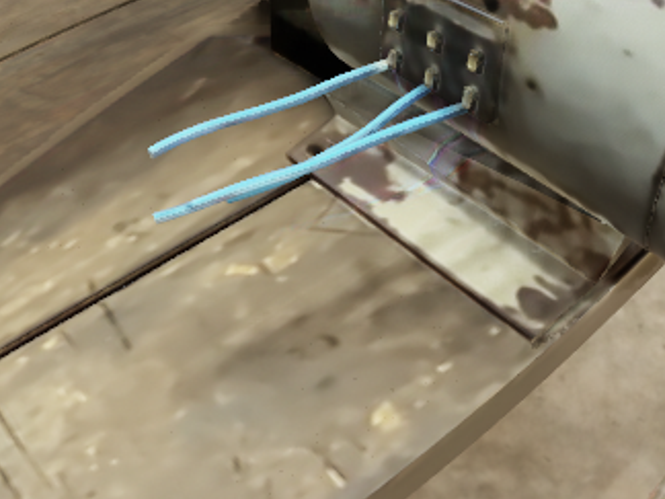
more distant of the surface at (388, 167) / the surface at (577, 298)	surface at (388, 167)
depth reading for the surface at (263, 56) (mm)	453
the surface at (76, 97) → the surface at (577, 298) length (mm)	301
farther target (the surface at (629, 25), the surface at (76, 97))	surface at (76, 97)
the surface at (42, 253) range from camera (mm)	351
point-to-point distance the surface at (42, 253)–the surface at (263, 56) (mm)	187
camera range to the surface at (577, 89) (mm)	254
3D dist the surface at (388, 167) to the surface at (629, 25) (mm)	170
